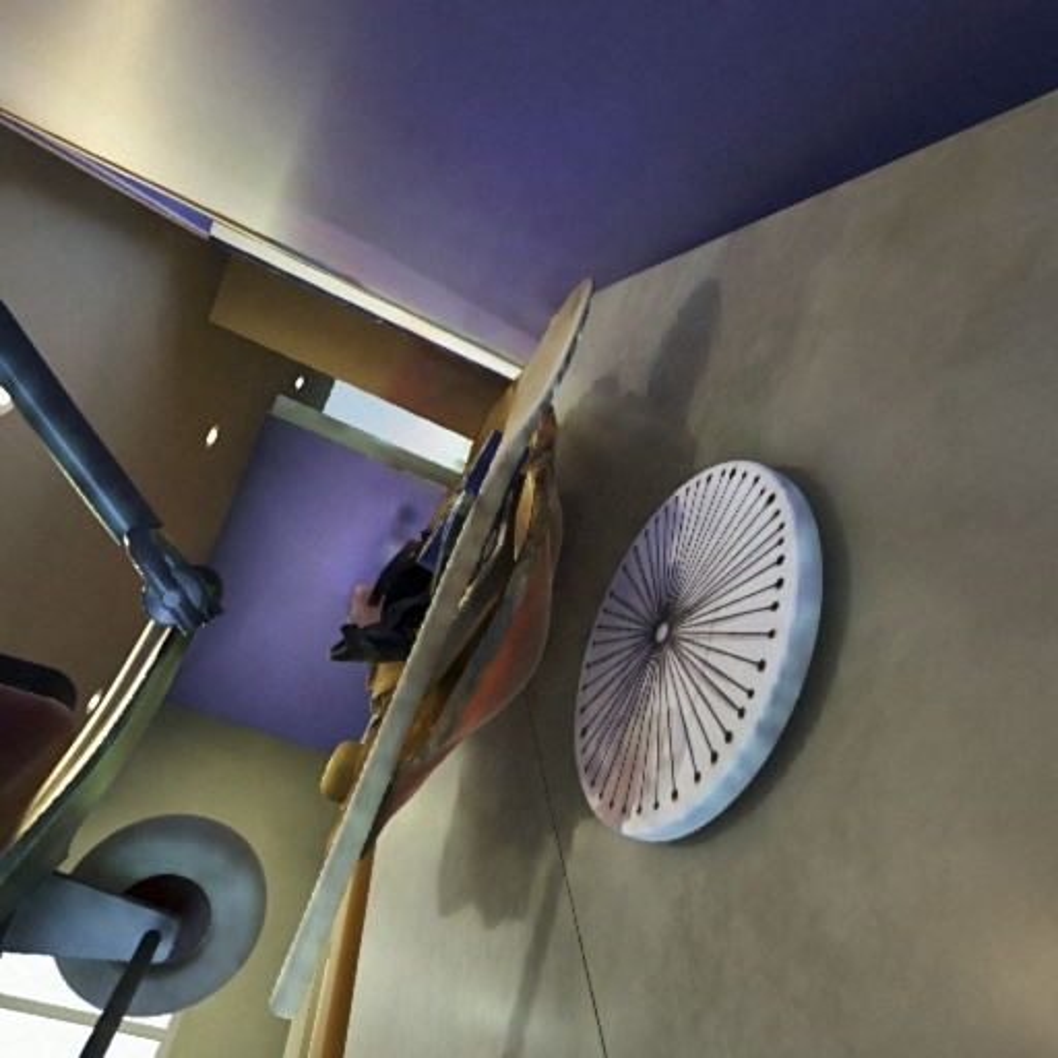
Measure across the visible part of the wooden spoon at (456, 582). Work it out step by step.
Physical span ≈ 30.0 cm
Opposite edges: (276, 1014), (583, 281)
Span in the image = sqrt((583 - 276)^2 + (1014 - 281)^2) = 795 px
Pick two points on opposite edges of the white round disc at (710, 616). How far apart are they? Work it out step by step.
Physical span ≈ 9.5 cm
Opposite edges: (637, 838), (761, 465)
Span in the image = sqrt((761 - 637)^2 + (838 - 465)^2) = 393 px
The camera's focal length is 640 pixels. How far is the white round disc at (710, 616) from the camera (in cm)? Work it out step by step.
Depth = focal length * physical span / span in the image = 640 * 9.5 / 393 = 15.5 cm
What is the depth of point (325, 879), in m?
0.199
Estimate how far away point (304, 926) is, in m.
0.194
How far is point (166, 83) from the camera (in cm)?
50.7
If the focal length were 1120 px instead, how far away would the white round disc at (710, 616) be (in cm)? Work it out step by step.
Depth = focal length * physical span / span in the image = 1120 * 9.5 / 393 = 27.1 cm
